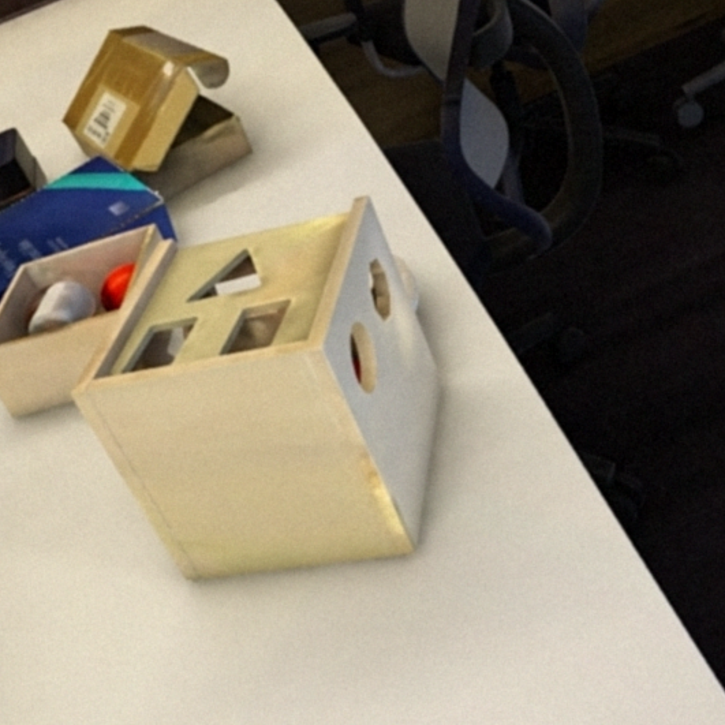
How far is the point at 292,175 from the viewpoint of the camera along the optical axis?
97.6 cm

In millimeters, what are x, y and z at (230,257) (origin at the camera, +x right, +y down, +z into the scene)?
(-75, -60, 592)

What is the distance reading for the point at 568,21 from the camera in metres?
1.807

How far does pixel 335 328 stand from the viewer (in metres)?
0.494

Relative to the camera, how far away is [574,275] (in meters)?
2.015

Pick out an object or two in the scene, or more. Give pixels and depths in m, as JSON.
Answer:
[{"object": "wooden shape sorter cube", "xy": [273, 418], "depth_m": 0.508}, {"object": "white rounded cylinder", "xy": [81, 301], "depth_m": 0.774}, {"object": "cardboard box", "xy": [118, 105], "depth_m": 1.079}]

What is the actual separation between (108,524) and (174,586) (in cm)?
8.4

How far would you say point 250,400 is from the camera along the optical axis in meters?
0.503

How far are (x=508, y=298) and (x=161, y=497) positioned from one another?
153.6 cm

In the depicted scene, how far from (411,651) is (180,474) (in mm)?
144

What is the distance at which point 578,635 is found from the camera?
18.98 inches

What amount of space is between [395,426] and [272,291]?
96 millimetres

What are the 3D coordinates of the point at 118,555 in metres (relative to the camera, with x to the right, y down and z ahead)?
(-0.143, 0.111, 0.636)

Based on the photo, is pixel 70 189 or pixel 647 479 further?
pixel 647 479

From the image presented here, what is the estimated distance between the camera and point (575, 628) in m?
0.485

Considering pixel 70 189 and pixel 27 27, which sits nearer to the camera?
pixel 70 189

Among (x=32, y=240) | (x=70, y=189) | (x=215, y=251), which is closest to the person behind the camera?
(x=215, y=251)

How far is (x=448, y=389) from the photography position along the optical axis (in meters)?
0.648
